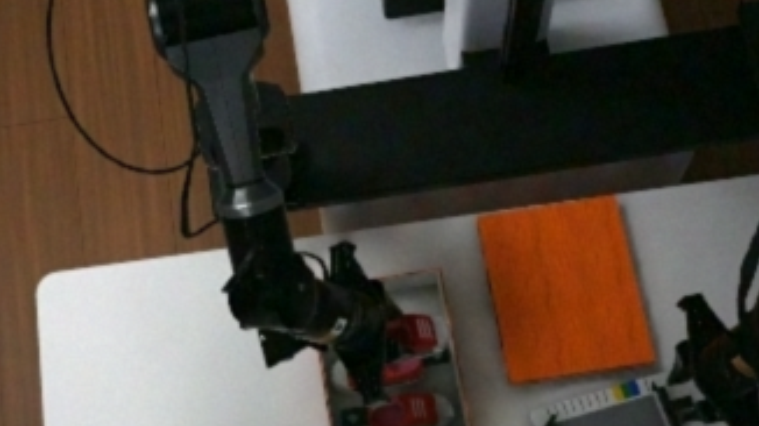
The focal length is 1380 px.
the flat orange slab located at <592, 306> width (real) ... 0.16 m
